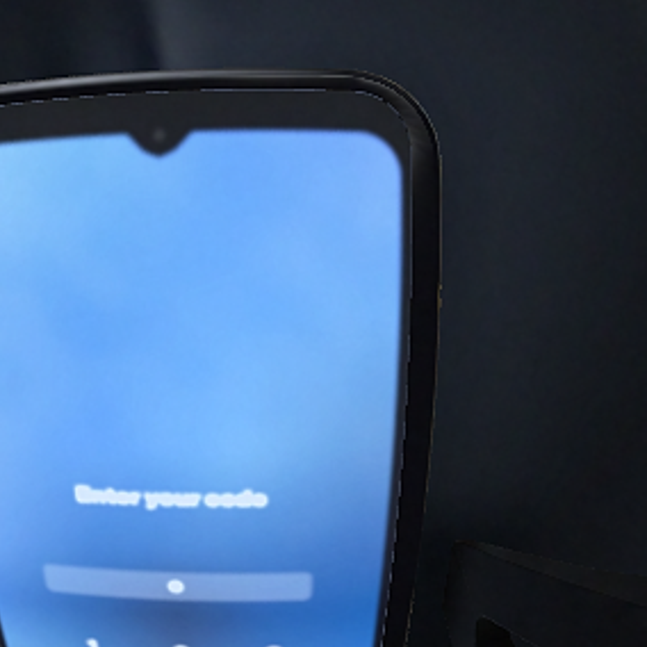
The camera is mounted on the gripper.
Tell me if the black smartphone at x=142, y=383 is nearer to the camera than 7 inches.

yes

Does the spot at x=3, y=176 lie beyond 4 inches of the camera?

no

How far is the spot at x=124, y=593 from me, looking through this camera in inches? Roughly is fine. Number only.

3

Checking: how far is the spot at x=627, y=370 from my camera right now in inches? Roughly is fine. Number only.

4

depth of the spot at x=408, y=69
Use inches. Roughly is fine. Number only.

3

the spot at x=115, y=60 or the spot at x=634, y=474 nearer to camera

spot at x=115, y=60

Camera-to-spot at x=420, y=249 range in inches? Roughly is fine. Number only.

3

